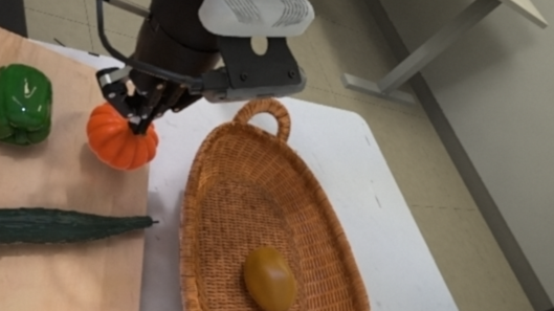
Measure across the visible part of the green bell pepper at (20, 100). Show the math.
Actual size ≈ 8.9 cm
Edge pixels: (17, 145), (23, 63)
Size in the image = √((23 − 17)² + (145 − 63)²) = 82 px
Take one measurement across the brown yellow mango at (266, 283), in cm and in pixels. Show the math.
Actual size ≈ 6.0 cm
Edge pixels: (249, 292), (291, 271)
Size in the image = √((291 − 249)² + (292 − 271)²) = 47 px
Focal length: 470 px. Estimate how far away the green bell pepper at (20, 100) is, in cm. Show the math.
Depth = focal length × actual size ÷ size in the image = 470 × 8.9 ÷ 82 = 51.0 cm
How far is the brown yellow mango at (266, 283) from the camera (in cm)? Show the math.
Depth = focal length × actual size ÷ size in the image = 470 × 6.0 ÷ 47 = 60.0 cm
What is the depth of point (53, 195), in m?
0.526
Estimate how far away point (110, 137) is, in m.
0.526
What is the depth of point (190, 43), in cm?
38.2
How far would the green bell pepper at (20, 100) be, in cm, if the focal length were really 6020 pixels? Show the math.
Depth = focal length × actual size ÷ size in the image = 6020 × 8.9 ÷ 82 = 653.4 cm
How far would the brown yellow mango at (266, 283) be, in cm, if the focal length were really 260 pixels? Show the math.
Depth = focal length × actual size ÷ size in the image = 260 × 6.0 ÷ 47 = 33.2 cm
